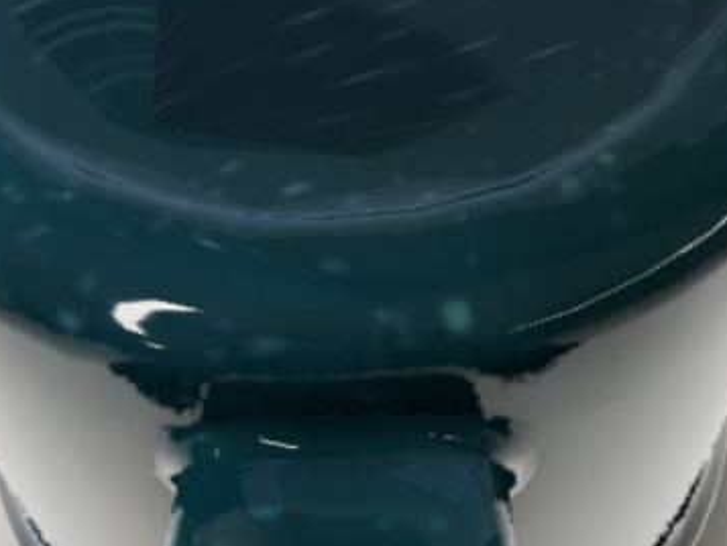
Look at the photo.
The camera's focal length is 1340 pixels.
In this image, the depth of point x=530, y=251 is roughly 9 centimetres.
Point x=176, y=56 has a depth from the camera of 11 centimetres.
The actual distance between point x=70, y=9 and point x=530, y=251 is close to 4 centimetres.
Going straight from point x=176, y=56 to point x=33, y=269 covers 2 centimetres.
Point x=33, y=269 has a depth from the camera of 9 centimetres.
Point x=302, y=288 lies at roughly 9 centimetres from the camera.
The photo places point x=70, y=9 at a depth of 11 centimetres.
